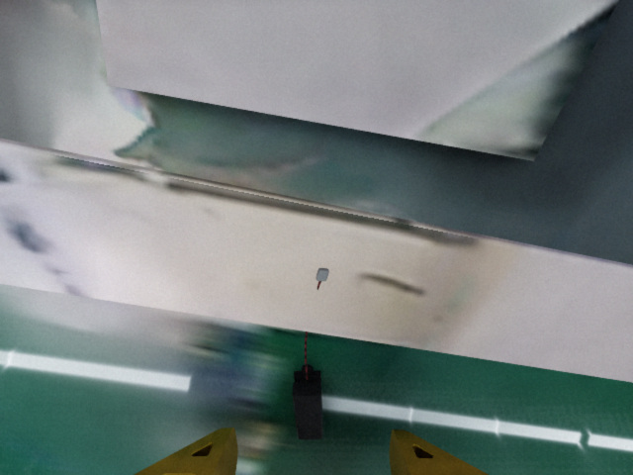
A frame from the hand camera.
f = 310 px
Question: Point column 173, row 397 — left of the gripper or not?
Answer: yes

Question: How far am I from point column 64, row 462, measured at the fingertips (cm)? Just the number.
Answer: 12.0

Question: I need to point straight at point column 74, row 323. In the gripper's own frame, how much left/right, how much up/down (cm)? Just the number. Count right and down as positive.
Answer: -7.3, -4.3

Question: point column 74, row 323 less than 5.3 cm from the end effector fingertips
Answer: no

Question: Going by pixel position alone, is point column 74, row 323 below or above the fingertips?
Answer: above

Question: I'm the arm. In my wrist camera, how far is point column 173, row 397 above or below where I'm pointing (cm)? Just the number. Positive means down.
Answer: -0.6

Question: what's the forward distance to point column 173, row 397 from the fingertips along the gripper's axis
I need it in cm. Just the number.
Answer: 1.2

